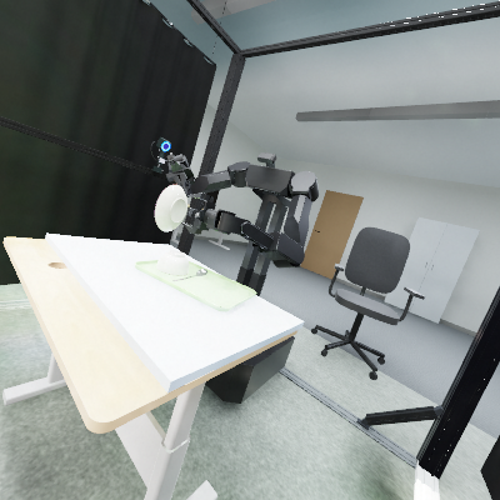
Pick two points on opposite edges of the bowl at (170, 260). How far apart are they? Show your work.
Physical span ≈ 10.3 cm
Edges: (157, 263), (188, 263)
Apparent span = 188 - 157 = 31 px
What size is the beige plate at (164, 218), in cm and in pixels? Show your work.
Physical span ≈ 16.5 cm
Edges: (171, 185), (171, 229)
Apparent span = 229 - 185 = 44 px
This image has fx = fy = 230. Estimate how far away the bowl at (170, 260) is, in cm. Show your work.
Distance = focal length * physical span / apparent span = 230 * 10.3 / 31 = 76.4 cm
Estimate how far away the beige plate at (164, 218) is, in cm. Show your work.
Distance = focal length * physical span / apparent span = 230 * 16.5 / 44 = 86.2 cm
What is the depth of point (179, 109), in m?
2.097
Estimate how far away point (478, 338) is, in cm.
104.4
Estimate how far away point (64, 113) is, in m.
1.501
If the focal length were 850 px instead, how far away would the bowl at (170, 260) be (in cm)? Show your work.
Distance = focal length * physical span / apparent span = 850 * 10.3 / 31 = 282.4 cm
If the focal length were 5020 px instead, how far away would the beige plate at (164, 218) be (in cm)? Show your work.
Distance = focal length * physical span / apparent span = 5020 * 16.5 / 44 = 1882.5 cm
